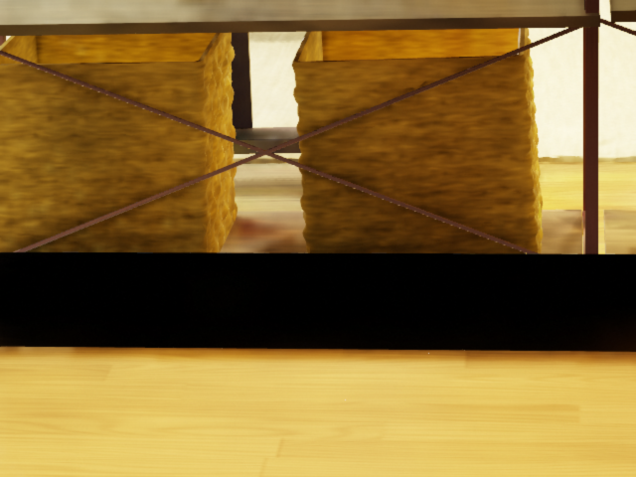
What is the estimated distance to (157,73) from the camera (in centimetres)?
287.9

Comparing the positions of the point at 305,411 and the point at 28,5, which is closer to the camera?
the point at 305,411

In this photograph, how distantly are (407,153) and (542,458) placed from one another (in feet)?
1.60

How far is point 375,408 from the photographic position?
276.3 cm

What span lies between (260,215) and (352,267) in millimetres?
376

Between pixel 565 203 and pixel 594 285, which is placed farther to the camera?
pixel 565 203

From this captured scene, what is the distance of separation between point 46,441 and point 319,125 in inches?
21.88

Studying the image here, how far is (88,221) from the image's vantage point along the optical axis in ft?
9.69

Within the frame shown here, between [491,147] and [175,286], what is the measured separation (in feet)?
1.52

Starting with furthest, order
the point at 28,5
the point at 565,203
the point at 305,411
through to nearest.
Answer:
the point at 565,203
the point at 28,5
the point at 305,411

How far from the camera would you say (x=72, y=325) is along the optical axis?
2.95 meters

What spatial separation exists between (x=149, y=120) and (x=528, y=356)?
59.8 cm

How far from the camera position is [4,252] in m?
2.92

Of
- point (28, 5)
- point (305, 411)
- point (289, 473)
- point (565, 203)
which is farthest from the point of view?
point (565, 203)

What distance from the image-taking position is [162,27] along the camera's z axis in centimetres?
282.3

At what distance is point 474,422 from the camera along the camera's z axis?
2.71 metres

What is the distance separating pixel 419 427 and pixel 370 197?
35.8 centimetres

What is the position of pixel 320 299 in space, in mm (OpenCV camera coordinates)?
(3, 82, 2895)

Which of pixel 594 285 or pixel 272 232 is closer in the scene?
pixel 594 285

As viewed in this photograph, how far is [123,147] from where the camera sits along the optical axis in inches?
114.67

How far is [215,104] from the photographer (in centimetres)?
298.6

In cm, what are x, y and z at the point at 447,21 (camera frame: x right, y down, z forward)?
(16.6, -27.8, 277.9)

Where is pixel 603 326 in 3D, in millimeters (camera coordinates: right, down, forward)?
(378, 116, 2865)
